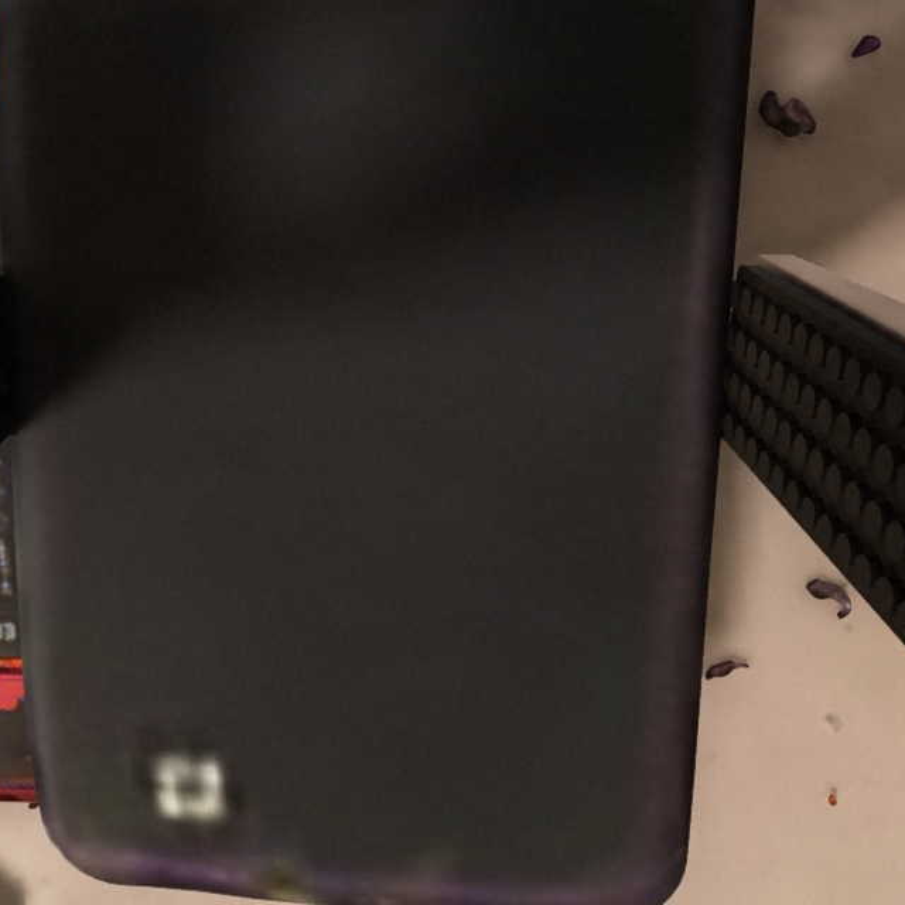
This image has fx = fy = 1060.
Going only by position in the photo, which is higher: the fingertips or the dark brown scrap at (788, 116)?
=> The dark brown scrap at (788, 116)
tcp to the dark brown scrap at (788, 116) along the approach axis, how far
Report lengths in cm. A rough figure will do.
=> Around 4 cm
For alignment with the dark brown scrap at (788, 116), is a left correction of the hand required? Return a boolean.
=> False
